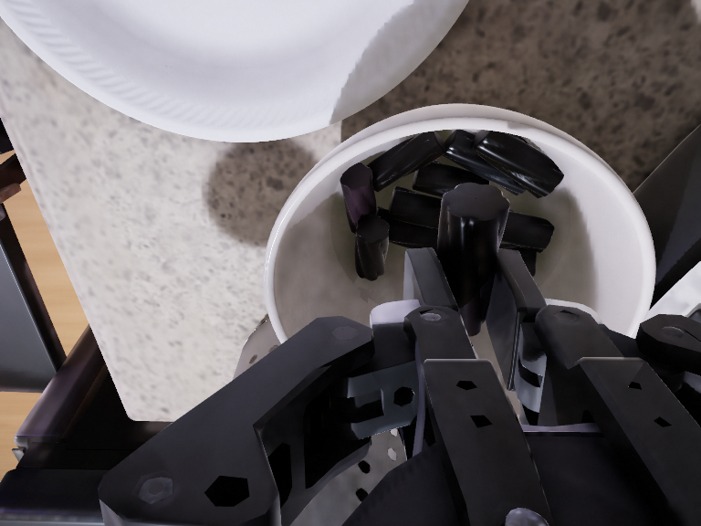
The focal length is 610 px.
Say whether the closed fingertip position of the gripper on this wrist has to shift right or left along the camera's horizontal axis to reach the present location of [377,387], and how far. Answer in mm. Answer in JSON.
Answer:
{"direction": "left", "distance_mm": 24}

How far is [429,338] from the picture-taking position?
0.117 m

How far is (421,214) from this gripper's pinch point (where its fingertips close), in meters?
0.128

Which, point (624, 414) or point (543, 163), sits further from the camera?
point (543, 163)

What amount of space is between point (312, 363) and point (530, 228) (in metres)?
0.209

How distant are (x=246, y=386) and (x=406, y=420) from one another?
1.54 inches

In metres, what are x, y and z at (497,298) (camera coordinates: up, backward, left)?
(-0.009, -0.154, -0.037)

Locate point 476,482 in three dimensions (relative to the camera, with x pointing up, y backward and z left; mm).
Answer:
(-27, -77, -16)

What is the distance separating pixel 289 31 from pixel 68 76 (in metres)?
0.099

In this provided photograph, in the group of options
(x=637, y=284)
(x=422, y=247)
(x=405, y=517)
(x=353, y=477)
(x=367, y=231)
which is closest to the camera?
(x=405, y=517)

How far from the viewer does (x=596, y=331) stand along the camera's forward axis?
12.0cm

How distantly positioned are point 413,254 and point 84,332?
476 mm

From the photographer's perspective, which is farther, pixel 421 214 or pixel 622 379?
pixel 421 214

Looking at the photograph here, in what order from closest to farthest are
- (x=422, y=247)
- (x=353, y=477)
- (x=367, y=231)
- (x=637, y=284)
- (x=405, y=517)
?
(x=405, y=517) < (x=637, y=284) < (x=353, y=477) < (x=367, y=231) < (x=422, y=247)

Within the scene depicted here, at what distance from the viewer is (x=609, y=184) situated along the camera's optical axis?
0.699 ft

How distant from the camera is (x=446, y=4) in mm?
240

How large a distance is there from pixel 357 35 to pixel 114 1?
10.8 cm

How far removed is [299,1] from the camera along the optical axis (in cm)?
26.3

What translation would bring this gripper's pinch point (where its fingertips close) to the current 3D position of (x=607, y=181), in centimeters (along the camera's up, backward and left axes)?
(3.4, -4.2, -5.9)

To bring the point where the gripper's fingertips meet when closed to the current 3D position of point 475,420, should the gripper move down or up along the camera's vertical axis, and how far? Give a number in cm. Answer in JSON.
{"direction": "down", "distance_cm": 1.7}

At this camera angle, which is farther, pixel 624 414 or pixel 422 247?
pixel 422 247

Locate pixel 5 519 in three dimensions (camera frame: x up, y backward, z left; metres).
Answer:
(-0.170, -0.409, 0.230)

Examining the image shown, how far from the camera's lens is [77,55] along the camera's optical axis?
0.266 meters

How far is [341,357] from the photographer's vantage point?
0.364 feet

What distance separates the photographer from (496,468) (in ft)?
0.260

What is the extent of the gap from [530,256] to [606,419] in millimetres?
216

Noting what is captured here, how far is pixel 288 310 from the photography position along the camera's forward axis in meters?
0.272
